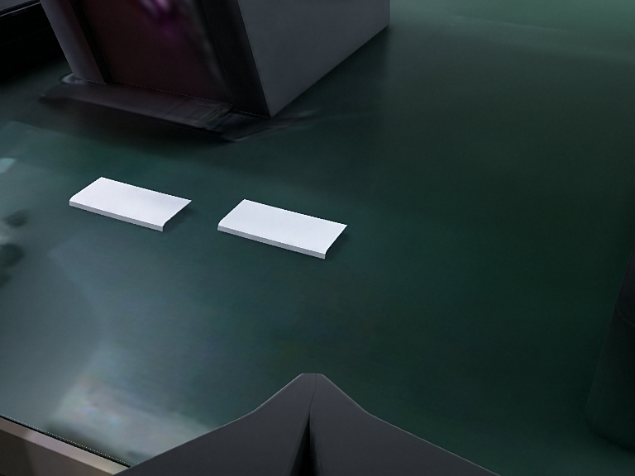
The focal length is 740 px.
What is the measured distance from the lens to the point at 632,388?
175 millimetres

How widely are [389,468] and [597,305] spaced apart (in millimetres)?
187

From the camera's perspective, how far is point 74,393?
0.20m

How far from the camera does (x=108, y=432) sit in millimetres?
188

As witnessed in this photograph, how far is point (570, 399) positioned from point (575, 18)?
0.35 m

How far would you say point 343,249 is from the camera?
0.26m

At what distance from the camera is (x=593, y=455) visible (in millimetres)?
182

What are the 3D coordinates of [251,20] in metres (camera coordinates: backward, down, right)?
(-0.311, -0.091, -0.028)

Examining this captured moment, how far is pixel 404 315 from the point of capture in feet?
0.75

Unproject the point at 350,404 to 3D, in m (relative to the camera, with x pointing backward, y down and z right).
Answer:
(-0.093, 0.021, 0.004)

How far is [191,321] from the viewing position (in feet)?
0.74

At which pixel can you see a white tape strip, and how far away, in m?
(102, 202), 0.277 m

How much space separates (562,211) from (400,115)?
102 millimetres

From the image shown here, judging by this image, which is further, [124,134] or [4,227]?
[124,134]

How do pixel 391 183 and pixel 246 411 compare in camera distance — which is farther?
pixel 391 183

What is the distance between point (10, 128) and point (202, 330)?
175 mm

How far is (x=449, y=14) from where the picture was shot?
48.6cm

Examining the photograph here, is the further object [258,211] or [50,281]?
[258,211]
